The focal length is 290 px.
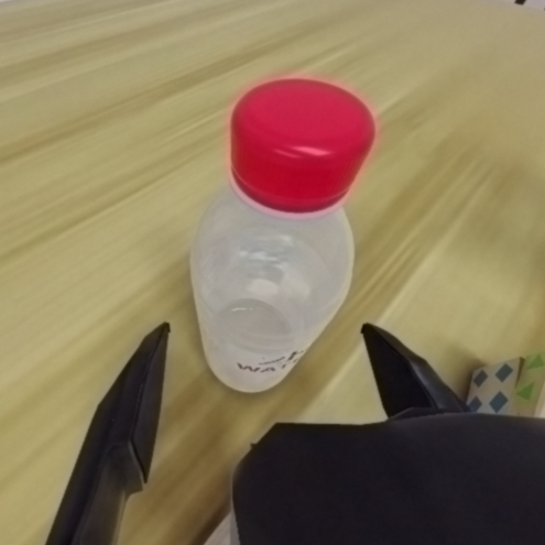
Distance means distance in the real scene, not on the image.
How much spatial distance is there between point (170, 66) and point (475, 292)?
1.539 ft

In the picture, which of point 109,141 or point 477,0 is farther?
point 477,0

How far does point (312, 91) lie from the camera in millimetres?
62

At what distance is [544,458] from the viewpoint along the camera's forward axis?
2.8 centimetres

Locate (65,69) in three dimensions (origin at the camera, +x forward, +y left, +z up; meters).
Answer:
(0.349, 0.313, 0.305)

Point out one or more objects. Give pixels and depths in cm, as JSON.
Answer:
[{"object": "bottle", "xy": [242, 307], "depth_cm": 8.6}]

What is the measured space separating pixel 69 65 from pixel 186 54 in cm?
18.1

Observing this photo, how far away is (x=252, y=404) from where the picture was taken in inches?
7.36

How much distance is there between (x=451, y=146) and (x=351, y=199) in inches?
6.32

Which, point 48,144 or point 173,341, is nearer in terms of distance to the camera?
point 173,341

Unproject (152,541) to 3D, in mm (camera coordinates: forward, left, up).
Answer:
(149, 63, -129)

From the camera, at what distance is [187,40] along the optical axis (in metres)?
0.437

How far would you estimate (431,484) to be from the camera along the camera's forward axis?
0.073ft

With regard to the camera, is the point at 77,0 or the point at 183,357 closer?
the point at 183,357

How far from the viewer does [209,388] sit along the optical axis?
0.186 meters

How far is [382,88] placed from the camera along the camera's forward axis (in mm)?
413

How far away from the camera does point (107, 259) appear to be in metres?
0.215

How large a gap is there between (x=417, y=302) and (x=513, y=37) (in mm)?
635
